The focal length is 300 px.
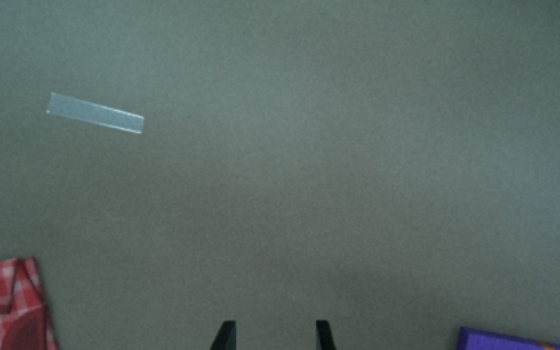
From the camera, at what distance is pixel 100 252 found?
438 mm

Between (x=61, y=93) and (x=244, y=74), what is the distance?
26.0cm

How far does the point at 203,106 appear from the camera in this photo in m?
0.434

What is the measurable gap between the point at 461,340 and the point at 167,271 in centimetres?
43.2

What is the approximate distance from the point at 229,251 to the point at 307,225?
0.390 feet

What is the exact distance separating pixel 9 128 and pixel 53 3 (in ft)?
0.611

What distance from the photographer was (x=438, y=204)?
430 millimetres

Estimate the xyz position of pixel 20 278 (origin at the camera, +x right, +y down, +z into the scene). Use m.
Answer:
(-0.364, 0.145, 0.431)

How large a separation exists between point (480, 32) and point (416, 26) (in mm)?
92

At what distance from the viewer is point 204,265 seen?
17.18 inches

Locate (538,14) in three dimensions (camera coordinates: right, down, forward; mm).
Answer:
(367, -227, 425)

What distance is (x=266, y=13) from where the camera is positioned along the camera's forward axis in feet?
1.413

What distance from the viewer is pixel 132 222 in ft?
1.434

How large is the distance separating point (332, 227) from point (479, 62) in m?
0.314

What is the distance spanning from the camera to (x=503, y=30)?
426 mm

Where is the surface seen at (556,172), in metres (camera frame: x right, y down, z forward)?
(0.398, -0.004, 0.427)

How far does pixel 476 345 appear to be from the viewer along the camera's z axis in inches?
16.19

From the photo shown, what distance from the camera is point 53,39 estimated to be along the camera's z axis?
0.436 metres
